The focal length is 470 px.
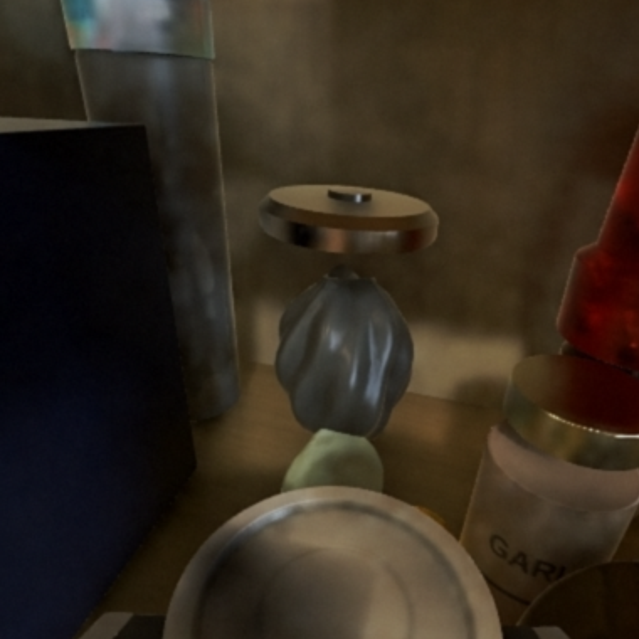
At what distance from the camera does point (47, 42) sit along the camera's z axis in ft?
0.762

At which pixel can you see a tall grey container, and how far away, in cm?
[120,9], 19.9 cm

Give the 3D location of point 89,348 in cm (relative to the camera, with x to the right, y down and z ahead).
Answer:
(-7.7, 1.0, 16.2)

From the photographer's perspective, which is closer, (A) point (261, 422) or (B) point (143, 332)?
(B) point (143, 332)

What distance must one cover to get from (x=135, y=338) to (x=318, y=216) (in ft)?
0.281

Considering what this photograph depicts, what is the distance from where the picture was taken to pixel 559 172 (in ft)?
0.791

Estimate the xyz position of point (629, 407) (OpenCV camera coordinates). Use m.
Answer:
(0.090, 0.026, 0.130)

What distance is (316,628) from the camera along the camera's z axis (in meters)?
0.065

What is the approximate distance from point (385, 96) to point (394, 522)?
0.234m

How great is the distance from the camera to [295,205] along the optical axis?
191 mm

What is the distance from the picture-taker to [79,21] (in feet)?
0.670

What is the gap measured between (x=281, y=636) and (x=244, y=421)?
0.745 feet

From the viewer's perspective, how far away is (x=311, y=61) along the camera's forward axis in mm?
262

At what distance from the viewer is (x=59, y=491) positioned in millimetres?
154

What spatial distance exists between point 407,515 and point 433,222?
0.464ft

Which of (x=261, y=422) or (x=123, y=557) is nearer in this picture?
(x=123, y=557)

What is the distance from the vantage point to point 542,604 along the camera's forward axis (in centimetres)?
11.4

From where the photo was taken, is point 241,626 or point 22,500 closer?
point 241,626

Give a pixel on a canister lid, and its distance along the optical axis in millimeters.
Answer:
(290, 217), 188 millimeters
